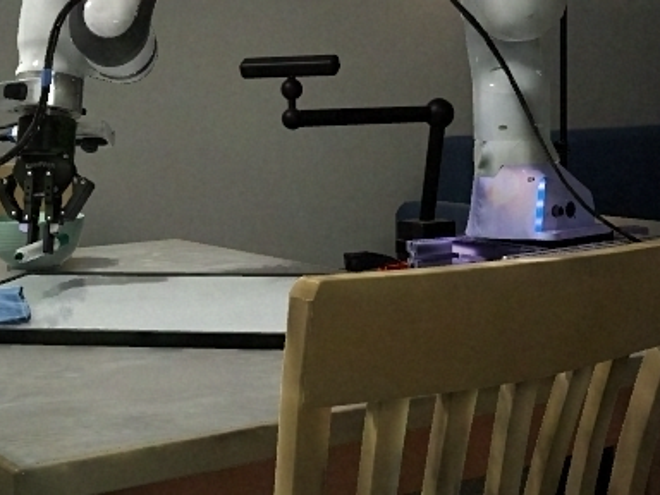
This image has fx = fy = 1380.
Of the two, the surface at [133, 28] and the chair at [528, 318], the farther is the surface at [133, 28].
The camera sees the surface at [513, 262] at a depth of 1.03m.
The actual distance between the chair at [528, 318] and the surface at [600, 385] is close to 0.17m.
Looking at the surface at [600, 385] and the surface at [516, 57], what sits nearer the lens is the surface at [600, 385].
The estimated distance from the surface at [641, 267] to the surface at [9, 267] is 1.23m.
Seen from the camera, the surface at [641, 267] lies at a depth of 1.10m.
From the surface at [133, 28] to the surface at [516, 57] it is 0.58m.
